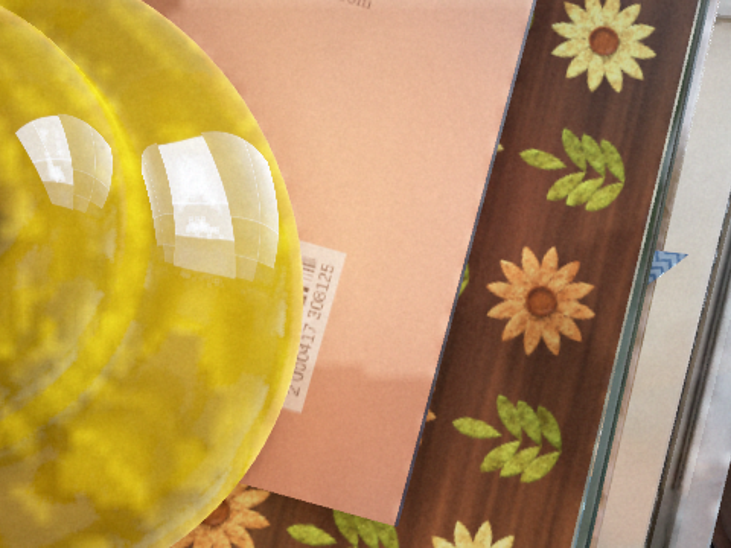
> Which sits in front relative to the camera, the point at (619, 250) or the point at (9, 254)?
The point at (9, 254).
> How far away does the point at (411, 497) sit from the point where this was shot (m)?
Approximately 0.225 m.
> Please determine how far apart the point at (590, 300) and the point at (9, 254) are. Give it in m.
Approximately 0.160 m.
